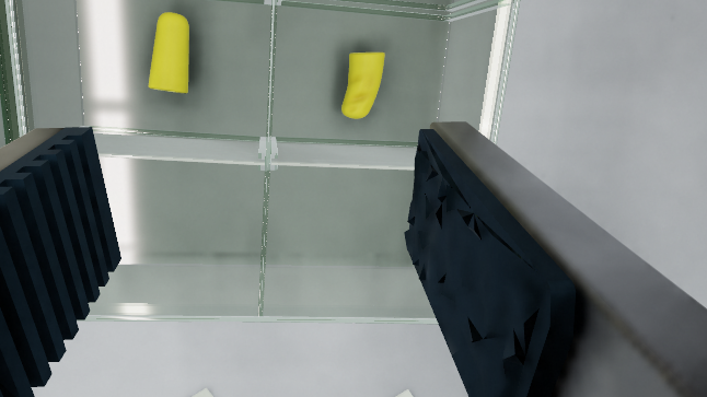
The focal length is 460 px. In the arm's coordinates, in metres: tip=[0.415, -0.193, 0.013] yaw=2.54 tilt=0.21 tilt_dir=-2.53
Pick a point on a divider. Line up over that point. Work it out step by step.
Divider: pixel (377, 154)
Spot straight below the gripper: (258, 132)
Gap right in the picture ≈ 0.039 m
Gap up in the picture ≈ -0.005 m
Picture right, in the arm's axes = (cos(yaw), sin(yaw)) = (cos(2.54), sin(2.54)) = (-0.824, 0.566)
Picture up, in the arm's axes = (-sin(yaw), cos(yaw)) = (-0.566, -0.824)
Move = gap right × picture right + gap up × picture up = 0.039 × (-0.824, 0.566) + (-0.005) × (-0.566, -0.824) = (-0.029, 0.026) m
Goal = tip + move = (0.415, -0.193) + (-0.029, 0.026) = (0.386, -0.167) m
Distance to move = √((-0.029)² + 0.026²) = 0.039 m
Lined up already (within 0.02 m)? 0.039 ≥ 0.02, so no
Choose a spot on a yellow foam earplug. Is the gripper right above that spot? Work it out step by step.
Yellow foam earplug: pixel (174, 69)
Spot straight below the gripper: (258, 132)
Gap right in the picture ≈ -0.025 m
Gap up in the picture ≈ 0.022 m
Picture right, in the arm's axes = (cos(yaw), sin(yaw)) = (cos(2.54), sin(2.54)) = (-0.824, 0.566)
Picture up, in the arm's axes = (-sin(yaw), cos(yaw)) = (-0.566, -0.824)
Move = gap right × picture right + gap up × picture up = -0.025 × (-0.824, 0.566) + 0.022 × (-0.566, -0.824) = (0.008, -0.032) m
Goal = tip + move = (0.415, -0.193) + (0.008, -0.032) = (0.423, -0.225) m
Distance to move = √(0.008² + (-0.032)²) = 0.033 m
Lined up (within 0.02 m)? 0.033 ≥ 0.02, so no
